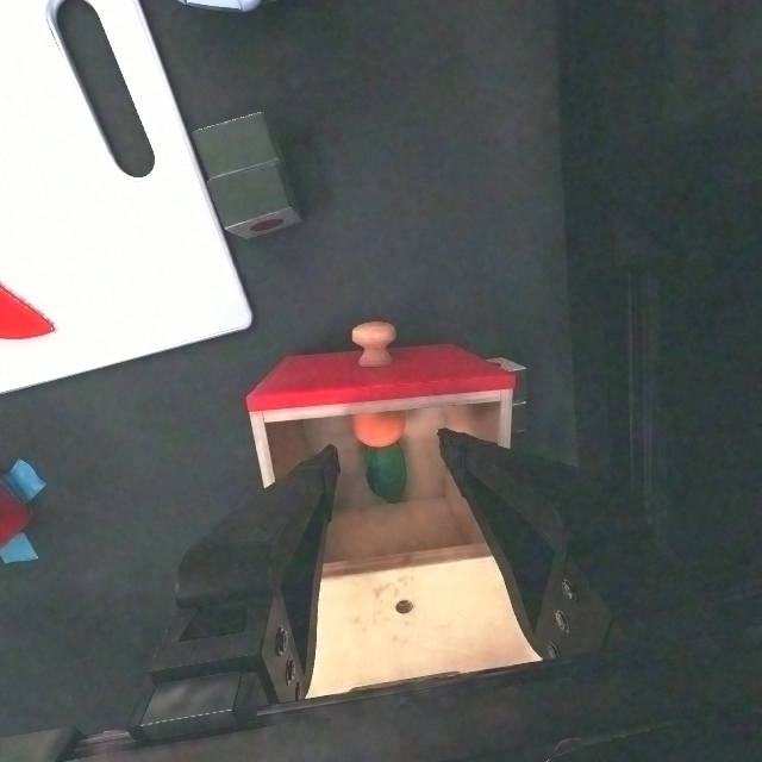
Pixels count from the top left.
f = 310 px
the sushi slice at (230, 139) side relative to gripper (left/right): left
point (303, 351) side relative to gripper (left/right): left
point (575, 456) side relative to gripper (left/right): right
